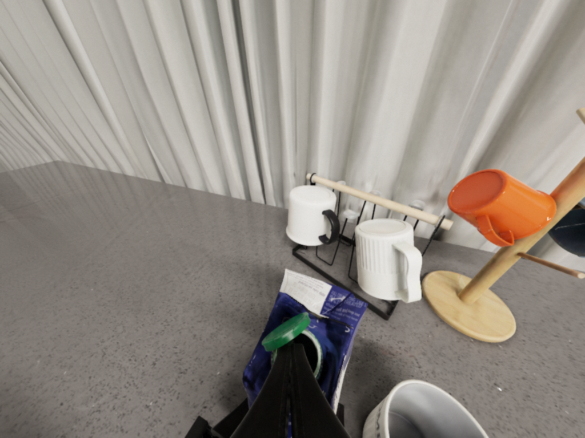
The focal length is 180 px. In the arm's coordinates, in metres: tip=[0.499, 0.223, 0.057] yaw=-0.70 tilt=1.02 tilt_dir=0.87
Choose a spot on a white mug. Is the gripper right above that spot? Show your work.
White mug: at (304, 223)
Where the gripper would land: (291, 369)
Gap right in the image ~ 0.022 m
Gap up in the image ~ 0.221 m
Image right, in the arm's axes = (cos(yaw), sin(yaw)) = (cos(-0.70), sin(-0.70)) = (0.765, -0.644)
Image up, in the arm's axes = (-sin(yaw), cos(yaw)) = (0.644, 0.765)
Move = gap right * image right + gap up * image up = 0.022 * (0.765, -0.644) + 0.221 * (0.644, 0.765) = (0.159, 0.155) m
Target = tip + move = (0.499, 0.223) + (0.159, 0.155) = (0.658, 0.378) m
Length of the move = sqrt(0.159**2 + 0.155**2) = 0.222 m
Lined up (within 0.02 m)? 0.222 >= 0.02, so no
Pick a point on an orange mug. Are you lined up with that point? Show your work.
Orange mug: at (501, 211)
Where the gripper would land: (291, 369)
Gap right in the image ~ 0.236 m
Gap up in the image ~ 0.137 m
Image right, in the arm's axes = (cos(yaw), sin(yaw)) = (cos(-0.70), sin(-0.70)) = (0.765, -0.644)
Image up, in the arm's axes = (-sin(yaw), cos(yaw)) = (0.644, 0.765)
Move = gap right * image right + gap up * image up = 0.236 * (0.765, -0.644) + 0.137 * (0.644, 0.765) = (0.269, -0.047) m
Target = tip + move = (0.499, 0.223) + (0.269, -0.047) = (0.768, 0.176) m
Length of the move = sqrt(0.269**2 + (-0.047)**2) = 0.273 m
Lined up (within 0.02 m)? 0.273 >= 0.02, so no
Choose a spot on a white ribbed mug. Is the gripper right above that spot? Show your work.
White ribbed mug: at (389, 278)
Where the gripper would land: (291, 369)
Gap right in the image ~ 0.132 m
Gap up in the image ~ 0.119 m
Image right, in the arm's axes = (cos(yaw), sin(yaw)) = (cos(-0.70), sin(-0.70)) = (0.765, -0.644)
Image up, in the arm's axes = (-sin(yaw), cos(yaw)) = (0.644, 0.765)
Move = gap right * image right + gap up * image up = 0.132 * (0.765, -0.644) + 0.119 * (0.644, 0.765) = (0.178, 0.006) m
Target = tip + move = (0.499, 0.223) + (0.178, 0.006) = (0.677, 0.229) m
Length of the move = sqrt(0.178**2 + 0.006**2) = 0.178 m
Lined up (within 0.02 m)? 0.178 >= 0.02, so no
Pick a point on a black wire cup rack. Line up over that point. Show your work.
Black wire cup rack: at (371, 198)
Where the gripper would land: (291, 369)
Gap right in the image ~ 0.129 m
Gap up in the image ~ 0.226 m
Image right, in the arm's axes = (cos(yaw), sin(yaw)) = (cos(-0.70), sin(-0.70)) = (0.765, -0.644)
Image up, in the arm's axes = (-sin(yaw), cos(yaw)) = (0.644, 0.765)
Move = gap right * image right + gap up * image up = 0.129 * (0.765, -0.644) + 0.226 * (0.644, 0.765) = (0.244, 0.090) m
Target = tip + move = (0.499, 0.223) + (0.244, 0.090) = (0.743, 0.313) m
Length of the move = sqrt(0.244**2 + 0.090**2) = 0.260 m
Lined up before moving (within 0.02 m)? 0.260 >= 0.02, so no
